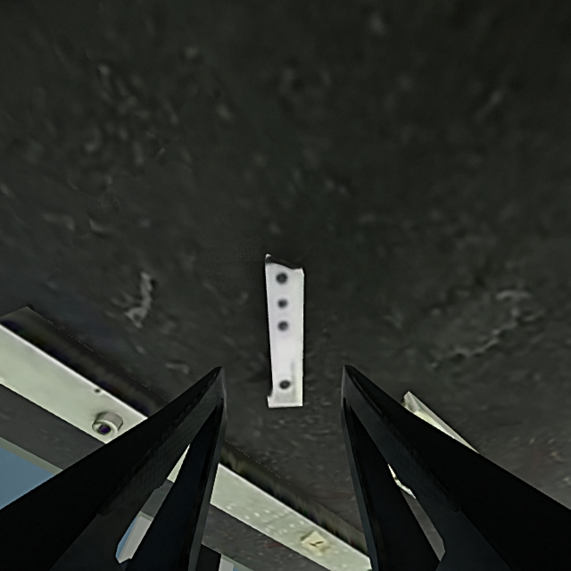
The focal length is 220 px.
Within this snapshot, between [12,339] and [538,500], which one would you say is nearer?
[538,500]

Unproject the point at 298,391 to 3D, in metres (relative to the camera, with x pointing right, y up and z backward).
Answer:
(0.007, -0.059, -0.125)

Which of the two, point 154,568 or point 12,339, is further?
point 12,339

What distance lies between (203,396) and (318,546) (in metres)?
0.22

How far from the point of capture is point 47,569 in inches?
1.06

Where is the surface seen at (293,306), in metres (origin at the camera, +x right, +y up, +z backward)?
(0.004, -0.010, -0.106)

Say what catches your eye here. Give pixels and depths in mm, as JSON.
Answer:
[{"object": "narrow white bracket", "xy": [285, 312], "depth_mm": 107}]

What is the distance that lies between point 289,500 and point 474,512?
0.19 metres

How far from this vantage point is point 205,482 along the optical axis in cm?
6.9

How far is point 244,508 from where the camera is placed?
0.16 meters

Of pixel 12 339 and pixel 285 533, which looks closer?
pixel 12 339

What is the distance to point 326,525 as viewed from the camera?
17.7cm

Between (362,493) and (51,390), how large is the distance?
0.531 feet

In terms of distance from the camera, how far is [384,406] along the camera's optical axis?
6.2cm

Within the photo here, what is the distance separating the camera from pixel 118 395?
12.5 centimetres

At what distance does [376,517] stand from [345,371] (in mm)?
40

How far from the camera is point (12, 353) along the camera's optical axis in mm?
114

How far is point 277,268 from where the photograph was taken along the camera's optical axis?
0.10 meters
